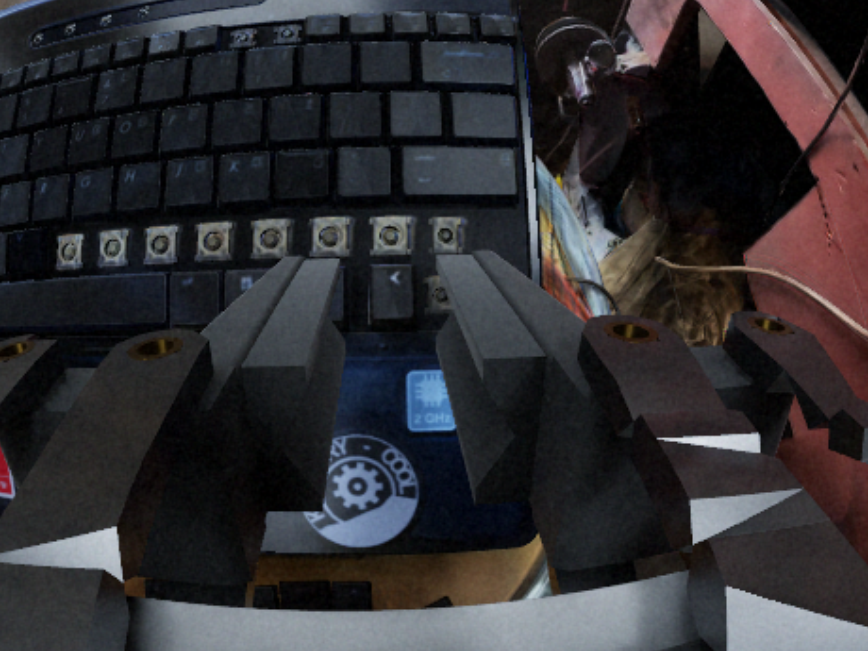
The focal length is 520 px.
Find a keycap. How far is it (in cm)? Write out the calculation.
Location: (385, 282)
Edge pixels: (392, 264), (392, 326)
Apparent span = 326 - 264 = 62 px
Real span ≈ 1.8 cm
Distance = focal length * real span / apparent span = 520 * 1.8 / 62 = 15.1 cm
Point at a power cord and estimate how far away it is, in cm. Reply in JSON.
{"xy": [795, 283], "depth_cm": 30.3}
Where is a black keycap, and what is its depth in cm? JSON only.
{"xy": [29, 246], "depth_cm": 14.2}
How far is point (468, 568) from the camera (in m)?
0.166
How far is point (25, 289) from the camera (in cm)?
14.3
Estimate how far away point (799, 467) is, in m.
0.303
